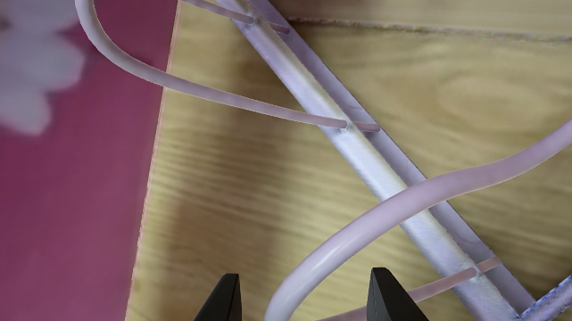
Query: How far does the wire rack near (x=458, y=267) lie from the point of view of this shot?
Result: about 9.1 inches
Query: Camera distance of the point at (x=476, y=150)?
Result: about 10.5 inches
Query: Distance of the point at (x=479, y=243) from the lens?
Result: about 10.2 inches
Query: How distant is the wire rack near (x=458, y=267) from the point at (x=479, y=243)?
Result: about 1.4 inches
Query: Depth difference? the point at (x=172, y=123) vs. the point at (x=257, y=287).
Result: about 2.4 inches
Query: is the point at (x=324, y=283) further away than 20 inches from cam
Write 1 for yes and 0 for no.
Result: 0
